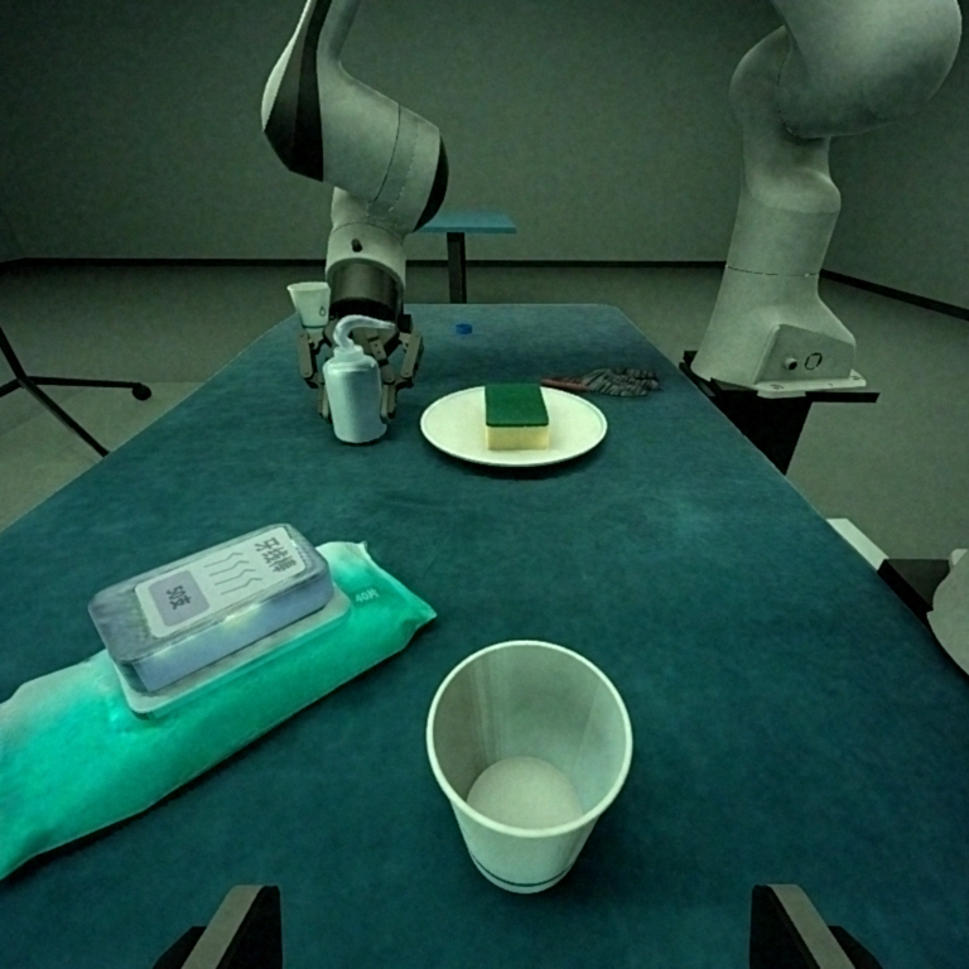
how much up/down does the arm need to go, in the tool frame, to face the surface at (707, 517) straight on
up 0.025 m
How far forward must the end effector still travel before its fingertips draw even with the plastic box at (172, 671)?
0.126 m
In a straight line, how far is the white paper cup at (511, 765) from the fingertips?
0.153 m
